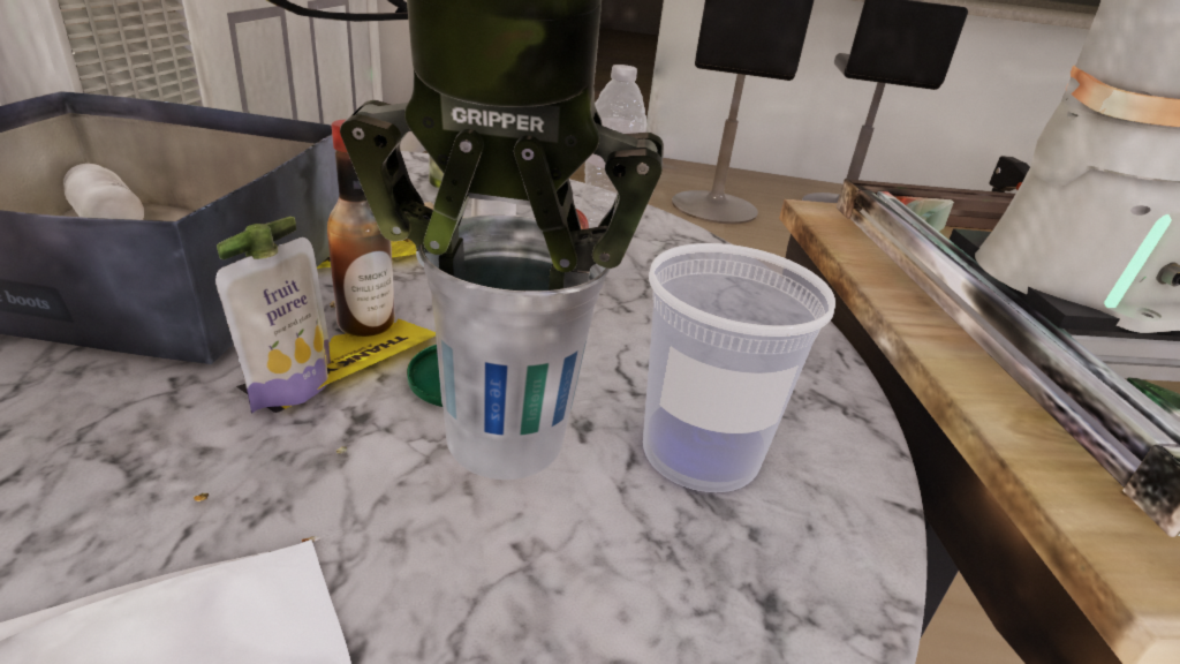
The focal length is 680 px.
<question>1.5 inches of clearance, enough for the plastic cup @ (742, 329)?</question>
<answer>No.</answer>
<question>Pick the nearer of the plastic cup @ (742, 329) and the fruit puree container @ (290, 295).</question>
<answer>The plastic cup.</answer>
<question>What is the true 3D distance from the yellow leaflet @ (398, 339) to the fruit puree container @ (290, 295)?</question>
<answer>4.6 inches.</answer>
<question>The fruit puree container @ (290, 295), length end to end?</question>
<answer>4.3 inches.</answer>
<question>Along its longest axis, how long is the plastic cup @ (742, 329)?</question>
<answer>6.6 inches.</answer>
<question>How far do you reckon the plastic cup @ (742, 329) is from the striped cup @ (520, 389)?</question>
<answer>5.2 inches.</answer>
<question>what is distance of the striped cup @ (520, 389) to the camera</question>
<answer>13.2 inches.</answer>
